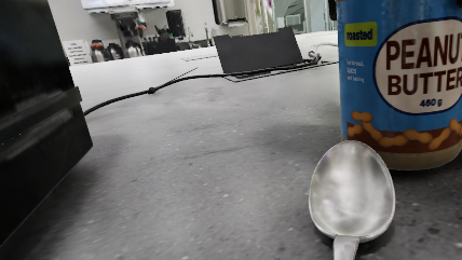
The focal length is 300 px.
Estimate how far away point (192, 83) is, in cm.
57.0
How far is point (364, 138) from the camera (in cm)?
17.6
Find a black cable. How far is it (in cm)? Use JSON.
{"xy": [175, 81], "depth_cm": 54.7}
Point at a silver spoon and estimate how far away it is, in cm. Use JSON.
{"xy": [367, 185], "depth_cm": 14.4}
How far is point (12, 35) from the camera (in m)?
0.160
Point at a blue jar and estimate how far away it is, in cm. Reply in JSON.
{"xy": [421, 108], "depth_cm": 15.6}
